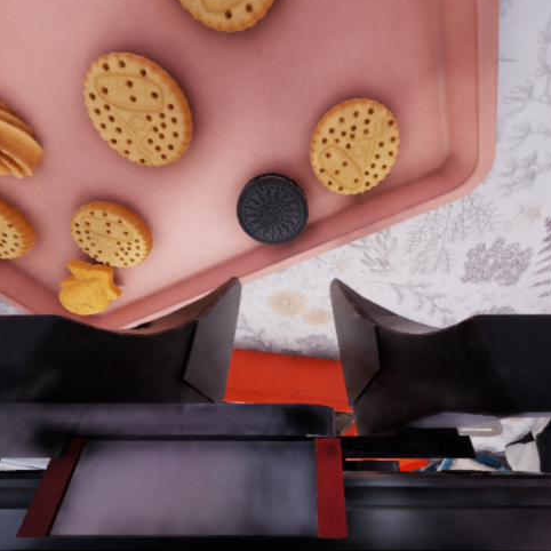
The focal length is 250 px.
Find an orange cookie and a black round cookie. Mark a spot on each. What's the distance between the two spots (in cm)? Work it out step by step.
Orange cookie: at (92, 281), depth ~ 18.8 cm
Black round cookie: at (276, 216), depth ~ 16.0 cm
Offset in the image plane ~ 14.7 cm
Depth offset = 18.8 - 16.0 = 2.8 cm
Distance = sqrt(offset in the image plane**2 + depth offset**2) = sqrt(14.7**2 + 2.8**2) = 15.0 cm
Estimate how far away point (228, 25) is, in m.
0.105
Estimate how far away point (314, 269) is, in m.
0.229
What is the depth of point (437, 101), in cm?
13.3
